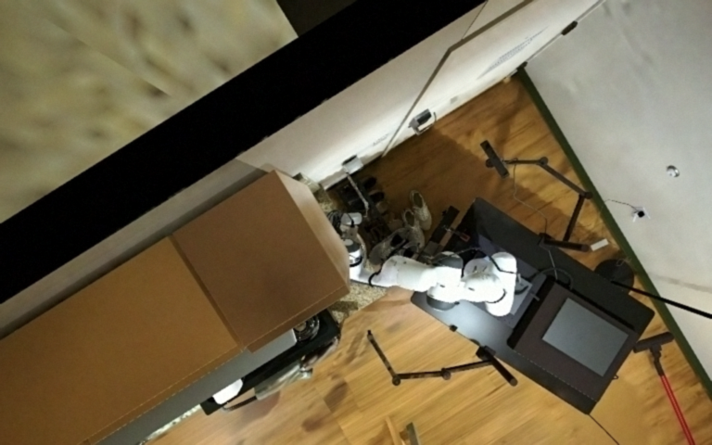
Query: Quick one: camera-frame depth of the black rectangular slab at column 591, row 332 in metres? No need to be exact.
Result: 2.3 m.
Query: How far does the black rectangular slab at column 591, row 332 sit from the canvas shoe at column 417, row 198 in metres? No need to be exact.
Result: Somewhere around 1.3 m.
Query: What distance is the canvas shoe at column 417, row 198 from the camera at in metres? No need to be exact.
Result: 3.2 m, roughly.
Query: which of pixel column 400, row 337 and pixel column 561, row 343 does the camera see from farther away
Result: Pixel column 400, row 337 sits farther back.
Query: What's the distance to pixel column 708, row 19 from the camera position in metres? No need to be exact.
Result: Roughly 1.7 m from the viewpoint.
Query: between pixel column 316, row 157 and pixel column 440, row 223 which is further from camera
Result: I'd go with pixel column 440, row 223.
